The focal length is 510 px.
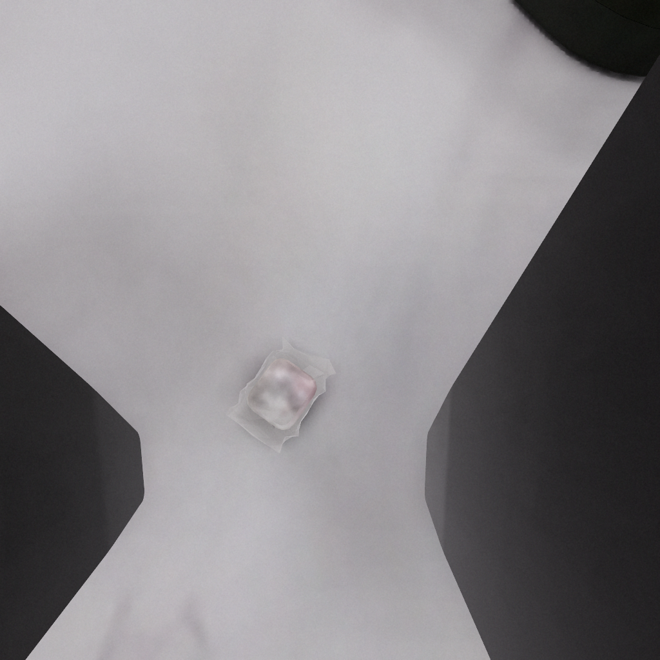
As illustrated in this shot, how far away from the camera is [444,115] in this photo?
156 millimetres

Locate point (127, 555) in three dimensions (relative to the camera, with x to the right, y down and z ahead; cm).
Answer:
(-4.8, 5.4, 12.1)

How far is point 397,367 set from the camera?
0.134m

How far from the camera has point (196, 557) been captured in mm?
121

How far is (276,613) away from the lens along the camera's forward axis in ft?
0.386

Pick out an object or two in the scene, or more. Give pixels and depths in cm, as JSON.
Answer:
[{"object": "candy", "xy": [273, 396], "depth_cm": 12.4}]

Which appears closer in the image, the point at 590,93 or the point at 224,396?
the point at 224,396

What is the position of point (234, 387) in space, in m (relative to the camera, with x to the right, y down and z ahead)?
(-0.025, 0.015, 0.133)

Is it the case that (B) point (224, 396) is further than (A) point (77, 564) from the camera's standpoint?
Yes

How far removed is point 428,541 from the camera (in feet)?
0.401

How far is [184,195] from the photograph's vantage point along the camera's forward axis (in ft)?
0.487

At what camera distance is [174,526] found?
0.404 ft

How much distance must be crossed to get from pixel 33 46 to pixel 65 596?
0.570 ft

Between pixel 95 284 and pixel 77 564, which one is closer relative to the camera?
pixel 77 564

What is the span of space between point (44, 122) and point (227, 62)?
0.195ft

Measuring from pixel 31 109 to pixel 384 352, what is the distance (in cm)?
13.2

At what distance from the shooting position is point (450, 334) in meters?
0.137

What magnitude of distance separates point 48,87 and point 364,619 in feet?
0.584
